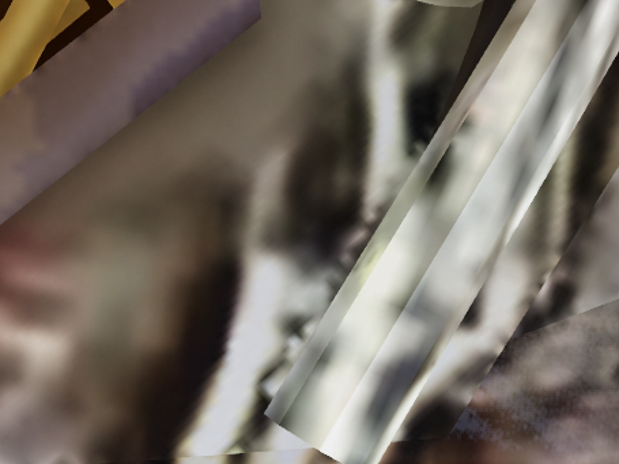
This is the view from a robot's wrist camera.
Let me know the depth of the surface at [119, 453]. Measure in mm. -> It's roughly 171 mm from the lens.
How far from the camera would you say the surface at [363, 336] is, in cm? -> Somewhere near 15.3 cm.
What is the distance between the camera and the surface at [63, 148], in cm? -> 16.6 cm from the camera.
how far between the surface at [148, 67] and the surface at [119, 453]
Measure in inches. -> Around 2.8 in, point to point.
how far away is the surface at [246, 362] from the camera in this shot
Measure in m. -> I'd estimate 0.174 m.
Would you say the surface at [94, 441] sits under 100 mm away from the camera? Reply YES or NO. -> NO
